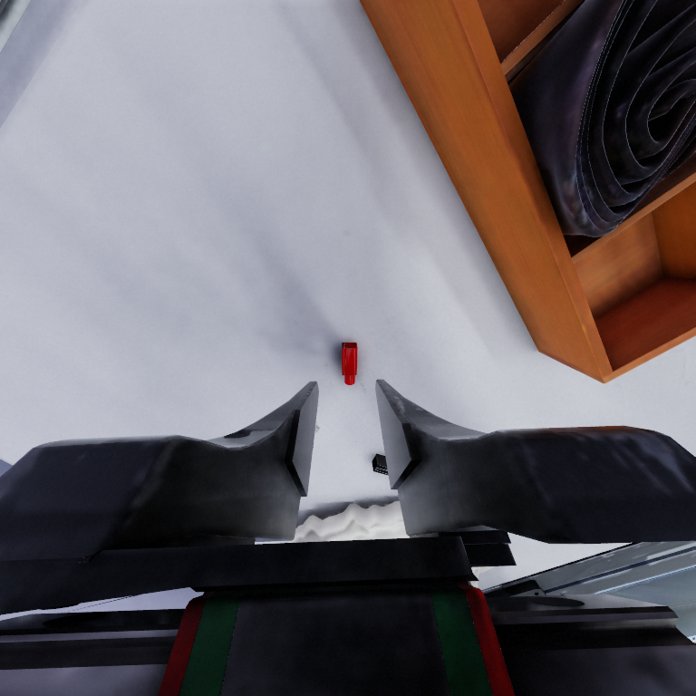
- distance from the surface at (55, 390) to the red pen cap at (350, 352): 25.3 cm
- d(the surface at (289, 118), the surface at (515, 4)): 11.6 cm
- the surface at (289, 118) vs the surface at (256, 326) farther: the surface at (256, 326)
- distance camera to the surface at (120, 22): 10.2 cm
- the red pen cap at (350, 352) observed depth: 16.0 cm
- Euclidean distance the surface at (120, 22) to the surface at (569, 145): 20.6 cm
